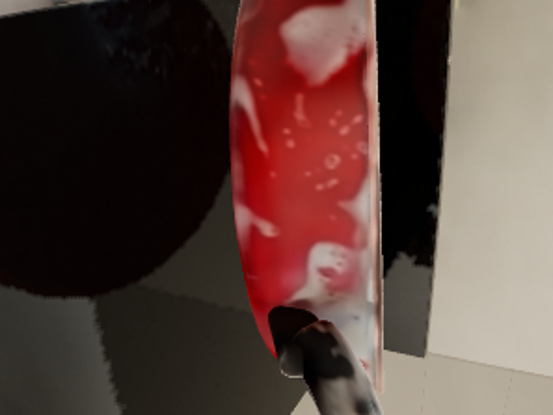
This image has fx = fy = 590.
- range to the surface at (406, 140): 554 millimeters
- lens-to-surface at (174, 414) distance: 373 millimeters
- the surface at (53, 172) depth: 259 millimeters
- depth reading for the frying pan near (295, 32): 209 millimeters
